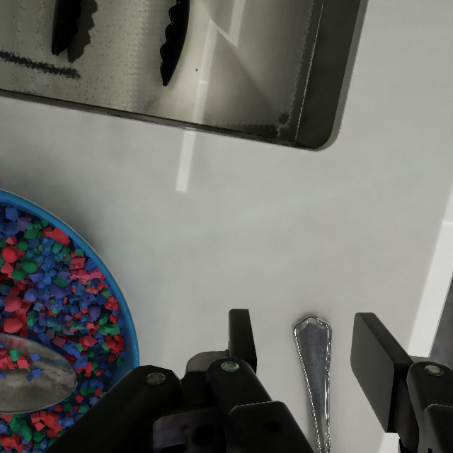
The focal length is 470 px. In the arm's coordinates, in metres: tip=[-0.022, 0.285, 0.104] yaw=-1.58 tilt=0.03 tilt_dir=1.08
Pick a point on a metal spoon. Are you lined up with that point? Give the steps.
Metal spoon: pixel (28, 396)
Going straight down, the gripper lands at: (270, 248)
Offset right in the image ≈ -0.129 m
Offset up in the image ≈ -0.073 m
Image right, in the arm's axes = (cos(yaw), sin(yaw)) = (cos(-1.58), sin(-1.58)) = (-0.009, -1.000)
Image up, in the arm's axes = (-sin(yaw), cos(yaw)) = (1.000, -0.009)
Move = offset right × image right + offset up × image up = -0.129 × (-0.009, -1.000) + (-0.073) × (1.000, -0.009) = (-0.072, 0.130) m
New position = tip + move = (-0.022, 0.285) + (-0.072, 0.130) = (-0.094, 0.415) m
Distance to move = √((-0.072)² + 0.130²) = 0.149 m
Lined up (within 0.02 m)? 0.149 ≥ 0.02, so no
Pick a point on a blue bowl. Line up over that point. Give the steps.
Blue bowl: pixel (132, 345)
Going straight down, the gripper lands at: (270, 248)
Offset right in the image ≈ -0.070 m
Offset up in the image ≈ -0.033 m
Image right, in the arm's axes = (cos(yaw), sin(yaw)) = (cos(-1.58), sin(-1.58)) = (-0.009, -1.000)
Image up, in the arm's axes = (-sin(yaw), cos(yaw)) = (1.000, -0.009)
Move = offset right × image right + offset up × image up = -0.070 × (-0.009, -1.000) + (-0.033) × (1.000, -0.009) = (-0.032, 0.070) m
New position = tip + move = (-0.022, 0.285) + (-0.032, 0.070) = (-0.054, 0.355) m
Distance to move = √((-0.032)² + 0.070²) = 0.077 m
Lined up before the move (within 0.02 m)? 0.077 ≥ 0.02, so no
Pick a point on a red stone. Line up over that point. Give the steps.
Red stone: pixel (8, 326)
Going straight down, the gripper lands at: (270, 248)
Offset right in the image ≈ -0.136 m
Offset up in the image ≈ -0.031 m
Image right, in the arm's axes = (cos(yaw), sin(yaw)) = (cos(-1.58), sin(-1.58)) = (-0.009, -1.000)
Image up, in the arm's axes = (-sin(yaw), cos(yaw)) = (1.000, -0.009)
Move = offset right × image right + offset up × image up = -0.136 × (-0.009, -1.000) + (-0.031) × (1.000, -0.009) = (-0.030, 0.136) m
New position = tip + move = (-0.022, 0.285) + (-0.030, 0.136) = (-0.052, 0.421) m
Distance to move = √((-0.030)² + 0.136²) = 0.139 m
Lined up before the move (within 0.02 m)? 0.139 ≥ 0.02, so no
